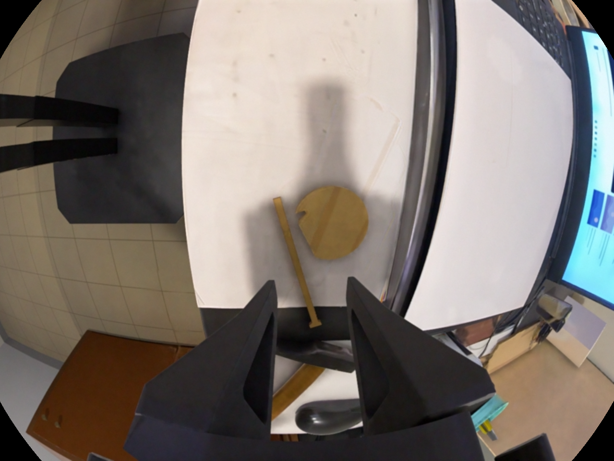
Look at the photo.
- farther object (pixel (82,148) | the thin wooden stick seen at (278,204)): pixel (82,148)
- range to the hammer seen at (315,350): 19 centimetres
- camera range to the white paper sheet seen at (470,250): 16 centimetres
- camera range to pixel (40,278): 84 centimetres
- farther object (pixel (178,71) | pixel (372,33)): pixel (178,71)
- farthest of pixel (77,96) and pixel (237,108): pixel (77,96)
